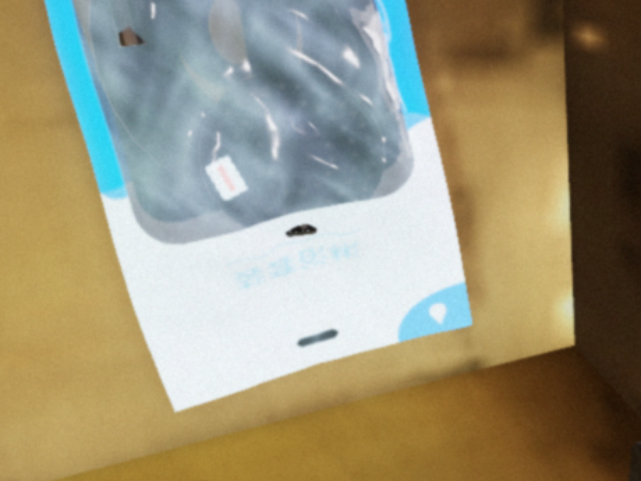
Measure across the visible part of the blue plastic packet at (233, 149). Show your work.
Actual size: about 15.6 cm
Opposite edges: (98, 189), (424, 94)
Size in pixels = sqrt((424 - 98)^2 + (189 - 94)^2) = 340 px
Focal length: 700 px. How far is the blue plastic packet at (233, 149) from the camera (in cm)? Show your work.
Distance from the camera = focal length * actual size / size in pixels = 700 * 15.6 / 340 = 32.1 cm
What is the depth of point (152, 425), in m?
0.413
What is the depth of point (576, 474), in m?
0.370
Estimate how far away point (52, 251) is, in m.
0.356
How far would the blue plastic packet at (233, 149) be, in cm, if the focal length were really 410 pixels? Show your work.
Distance from the camera = focal length * actual size / size in pixels = 410 * 15.6 / 340 = 18.8 cm
